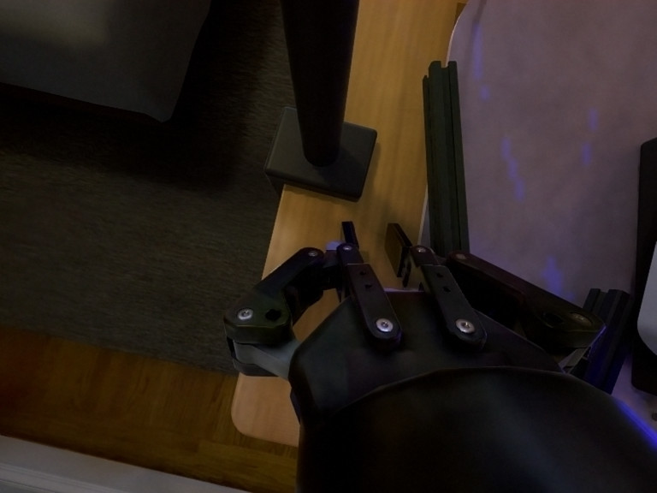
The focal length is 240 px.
From the viewpoint of this photo, the point at [58, 120] is 1.031 meters away.
The direct distance between the point at [58, 120] and the point at [369, 323] works out to 1.632 meters.
Relative to the camera, the point at [369, 323] sits at a depth of 0.074 meters.
